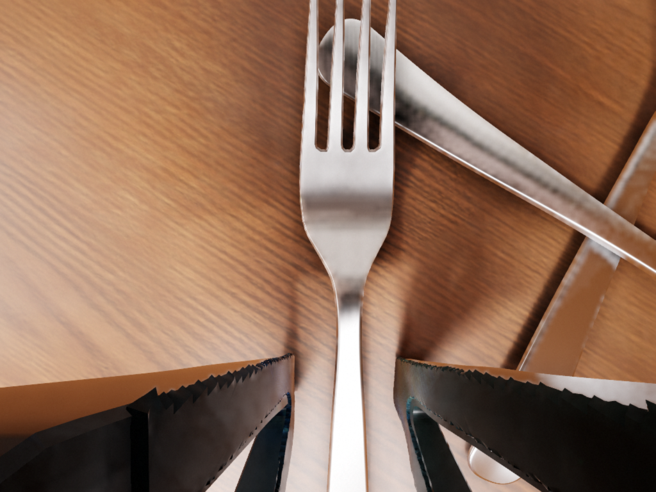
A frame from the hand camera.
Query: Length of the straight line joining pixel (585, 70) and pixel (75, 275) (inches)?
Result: 6.4in
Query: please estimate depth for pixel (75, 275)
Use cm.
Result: 8.3cm
